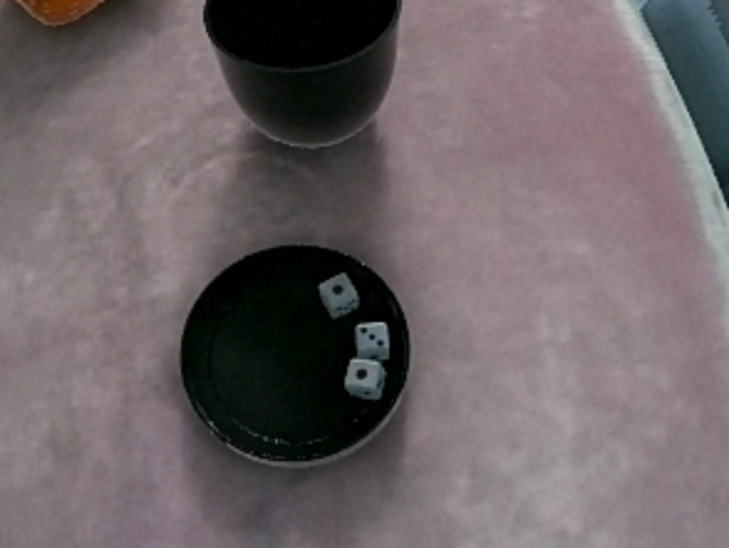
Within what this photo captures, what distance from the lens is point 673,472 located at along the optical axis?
225 millimetres

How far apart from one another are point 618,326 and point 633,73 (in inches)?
5.42

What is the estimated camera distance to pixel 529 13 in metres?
0.328

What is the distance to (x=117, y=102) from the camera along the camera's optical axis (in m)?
0.307

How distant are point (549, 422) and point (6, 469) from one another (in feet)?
0.676

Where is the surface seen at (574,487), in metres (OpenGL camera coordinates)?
(0.074, -0.077, -0.225)

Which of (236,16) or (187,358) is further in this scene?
(236,16)

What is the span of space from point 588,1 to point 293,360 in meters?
0.248

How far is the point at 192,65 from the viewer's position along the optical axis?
31.6 cm

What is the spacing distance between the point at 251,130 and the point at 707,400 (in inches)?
8.88

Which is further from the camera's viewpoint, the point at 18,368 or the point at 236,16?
the point at 236,16

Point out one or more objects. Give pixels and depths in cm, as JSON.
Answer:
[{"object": "black container", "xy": [291, 397], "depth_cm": 23.9}]

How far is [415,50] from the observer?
0.316 metres

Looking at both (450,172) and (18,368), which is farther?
(450,172)

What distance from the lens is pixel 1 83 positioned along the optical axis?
0.317 m

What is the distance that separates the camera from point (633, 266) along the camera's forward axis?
262mm

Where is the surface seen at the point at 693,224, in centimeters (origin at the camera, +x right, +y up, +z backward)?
(14.4, 1.9, -27.0)

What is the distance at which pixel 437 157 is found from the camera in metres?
0.288
